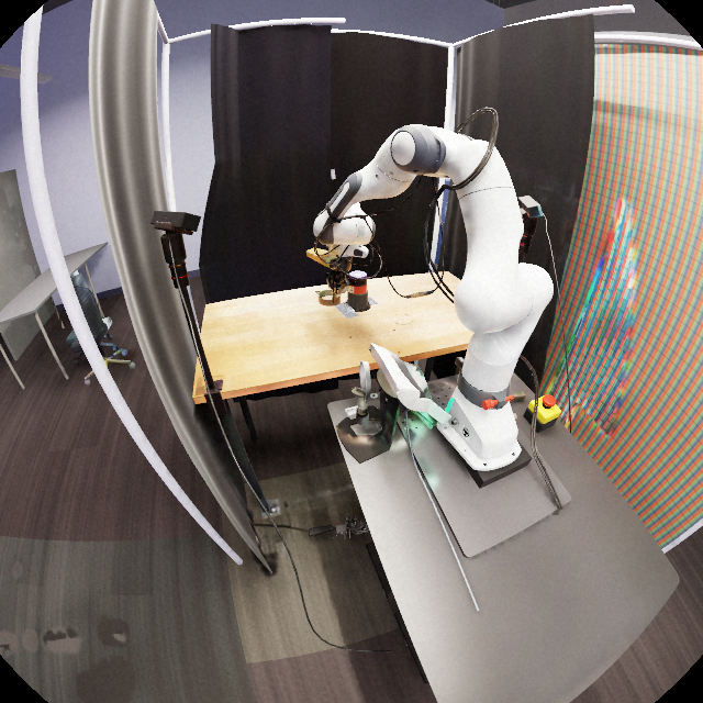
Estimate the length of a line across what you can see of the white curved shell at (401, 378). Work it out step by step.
Actual span ≈ 22.0 cm
Edge pixels: (372, 343), (436, 420)
Span in the image = √((436 - 372)² + (420 - 343)²) = 100 px
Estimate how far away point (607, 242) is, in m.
0.895
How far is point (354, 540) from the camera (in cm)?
128.6
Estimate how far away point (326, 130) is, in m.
1.195
